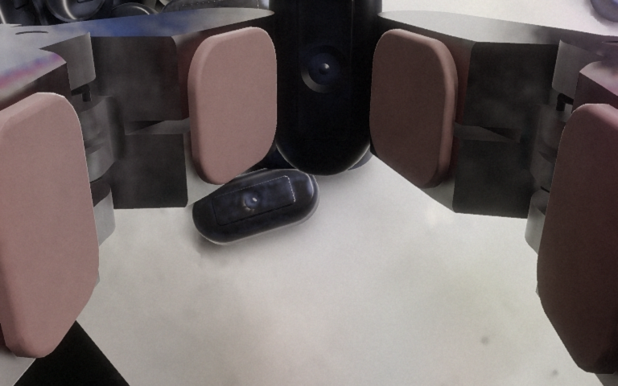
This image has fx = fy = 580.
Q: What distance is the point at (190, 128) from the camera at?
a. 4.3 inches
b. 20.3 inches
c. 9.4 inches
A: a
Q: In this picture, how far from the camera is the point at (180, 134)?
a. 1.1 inches
b. 4.3 inches
c. 2.7 inches
d. 1.8 inches
A: b
Q: what depth is the point at (59, 262) at
a. 2.8 inches
b. 4.8 inches
c. 8.1 inches
A: a
Q: What depth does the camera see the point at (504, 51) at?
a. 6.2 inches
b. 1.6 inches
c. 2.5 inches
d. 3.9 inches
A: d
Q: Depth comparison between the point at (175, 348) and the point at (523, 195): which is farther?
a. the point at (175, 348)
b. the point at (523, 195)
A: a
